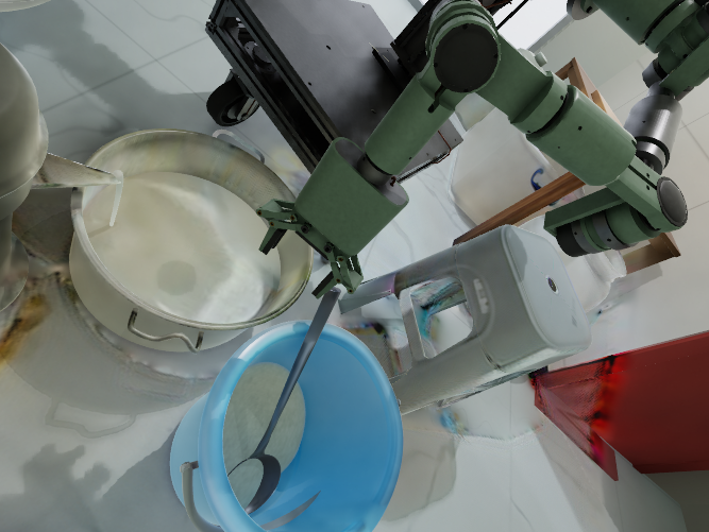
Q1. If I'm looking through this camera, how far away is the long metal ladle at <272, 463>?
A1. about 0.763 meters

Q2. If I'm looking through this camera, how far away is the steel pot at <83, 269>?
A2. about 0.660 meters

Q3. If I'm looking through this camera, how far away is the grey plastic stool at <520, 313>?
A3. about 0.710 meters

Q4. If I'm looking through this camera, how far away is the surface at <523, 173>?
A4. about 1.550 meters

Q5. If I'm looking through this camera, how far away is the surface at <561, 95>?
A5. about 0.327 meters

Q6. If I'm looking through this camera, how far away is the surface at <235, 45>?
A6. about 0.875 meters

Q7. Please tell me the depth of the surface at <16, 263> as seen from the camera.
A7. about 0.674 meters

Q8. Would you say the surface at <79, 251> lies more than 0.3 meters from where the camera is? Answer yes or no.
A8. yes

